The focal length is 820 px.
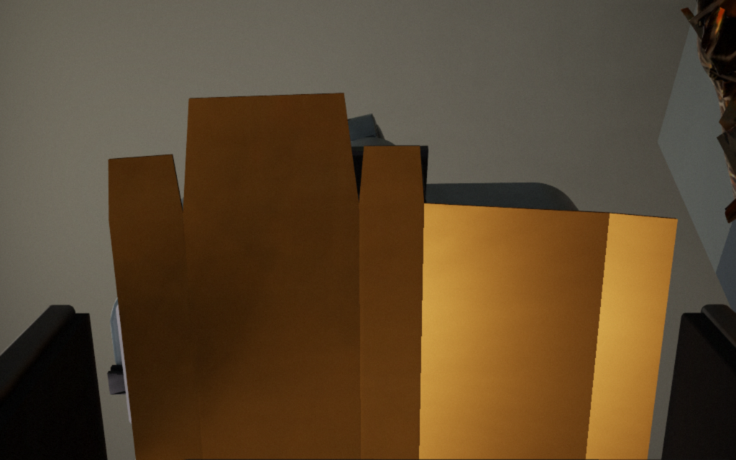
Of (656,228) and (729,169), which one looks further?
(729,169)

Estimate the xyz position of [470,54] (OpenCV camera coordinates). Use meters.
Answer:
(0.228, -0.390, 1.816)

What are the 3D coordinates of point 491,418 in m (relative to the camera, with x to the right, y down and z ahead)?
(0.021, 0.031, 0.135)

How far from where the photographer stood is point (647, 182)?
181.0 cm

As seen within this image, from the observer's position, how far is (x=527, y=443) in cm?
13.5

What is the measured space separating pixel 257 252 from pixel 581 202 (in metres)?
1.806

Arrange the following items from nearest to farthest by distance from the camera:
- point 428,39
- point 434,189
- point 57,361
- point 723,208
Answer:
1. point 57,361
2. point 434,189
3. point 723,208
4. point 428,39

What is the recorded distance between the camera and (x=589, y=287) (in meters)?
0.124

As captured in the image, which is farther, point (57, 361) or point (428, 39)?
point (428, 39)

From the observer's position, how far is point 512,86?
5.956ft

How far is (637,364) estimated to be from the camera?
0.414 feet

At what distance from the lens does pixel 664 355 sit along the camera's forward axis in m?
1.922

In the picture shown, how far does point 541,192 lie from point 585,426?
173 mm

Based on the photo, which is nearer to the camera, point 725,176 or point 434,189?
point 434,189

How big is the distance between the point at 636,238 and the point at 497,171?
178.6 centimetres

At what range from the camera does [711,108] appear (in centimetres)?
127.9

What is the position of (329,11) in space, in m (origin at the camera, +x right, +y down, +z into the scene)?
(-0.088, -0.498, 1.861)

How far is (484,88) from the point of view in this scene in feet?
6.010

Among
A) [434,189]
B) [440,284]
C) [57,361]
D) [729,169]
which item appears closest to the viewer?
[57,361]

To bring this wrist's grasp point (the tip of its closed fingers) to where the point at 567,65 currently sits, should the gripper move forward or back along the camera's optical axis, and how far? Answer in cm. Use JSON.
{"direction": "forward", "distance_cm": 164.8}

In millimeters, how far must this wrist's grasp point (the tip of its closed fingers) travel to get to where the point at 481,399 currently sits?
18

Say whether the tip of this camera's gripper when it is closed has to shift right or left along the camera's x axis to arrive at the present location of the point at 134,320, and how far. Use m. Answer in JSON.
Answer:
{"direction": "left", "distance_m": 0.038}

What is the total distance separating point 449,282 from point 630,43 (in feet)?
5.705

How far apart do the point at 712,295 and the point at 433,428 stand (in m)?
1.884

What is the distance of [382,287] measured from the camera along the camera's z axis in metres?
0.130

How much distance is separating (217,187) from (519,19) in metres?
1.744

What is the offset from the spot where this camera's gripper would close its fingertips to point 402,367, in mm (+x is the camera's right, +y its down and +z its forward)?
(3, -3, 8)
